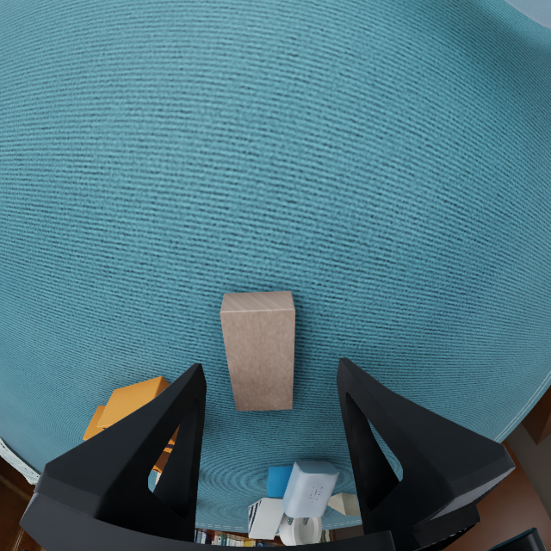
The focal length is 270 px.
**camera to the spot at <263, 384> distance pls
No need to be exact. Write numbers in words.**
Eleven centimetres

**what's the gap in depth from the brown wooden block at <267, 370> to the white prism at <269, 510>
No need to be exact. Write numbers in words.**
Ten centimetres

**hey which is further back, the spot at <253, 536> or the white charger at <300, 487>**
The spot at <253, 536>

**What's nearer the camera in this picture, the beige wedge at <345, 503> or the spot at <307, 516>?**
The spot at <307, 516>

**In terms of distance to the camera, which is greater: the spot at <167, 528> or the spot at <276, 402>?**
The spot at <276, 402>

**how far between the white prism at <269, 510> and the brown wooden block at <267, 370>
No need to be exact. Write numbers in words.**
Twenty-two centimetres

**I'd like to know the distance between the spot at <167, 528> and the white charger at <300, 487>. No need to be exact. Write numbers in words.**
Thirteen centimetres

